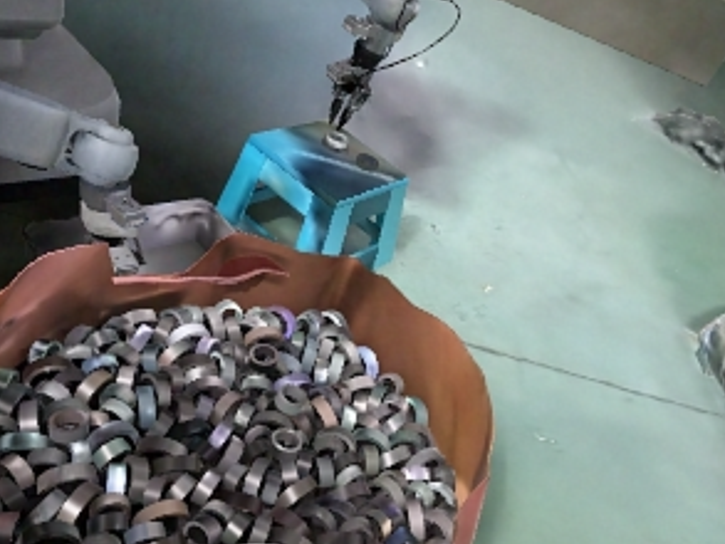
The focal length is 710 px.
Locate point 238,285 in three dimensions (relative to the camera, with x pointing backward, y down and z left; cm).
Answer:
(-98.0, 2.3, 16.1)

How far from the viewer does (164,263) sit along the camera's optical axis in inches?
62.43

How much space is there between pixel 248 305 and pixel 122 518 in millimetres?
377

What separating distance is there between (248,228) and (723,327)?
134.5 centimetres

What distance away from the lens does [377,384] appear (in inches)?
36.38

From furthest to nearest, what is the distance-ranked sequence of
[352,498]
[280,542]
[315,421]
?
[315,421]
[352,498]
[280,542]

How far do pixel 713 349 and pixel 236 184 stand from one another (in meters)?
1.335

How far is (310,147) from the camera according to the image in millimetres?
1661

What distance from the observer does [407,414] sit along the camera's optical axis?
930mm

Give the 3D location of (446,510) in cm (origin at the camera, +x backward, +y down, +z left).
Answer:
(-79.1, 27.8, -9.9)

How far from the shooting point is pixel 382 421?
907 millimetres

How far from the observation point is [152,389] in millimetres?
809

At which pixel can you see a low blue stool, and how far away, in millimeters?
[293,166], 1573 millimeters

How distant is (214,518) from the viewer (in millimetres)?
710

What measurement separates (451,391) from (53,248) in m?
0.926

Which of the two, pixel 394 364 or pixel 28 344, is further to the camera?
pixel 394 364

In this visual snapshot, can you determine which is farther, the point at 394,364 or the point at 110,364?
the point at 394,364

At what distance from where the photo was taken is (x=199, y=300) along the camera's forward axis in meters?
0.962
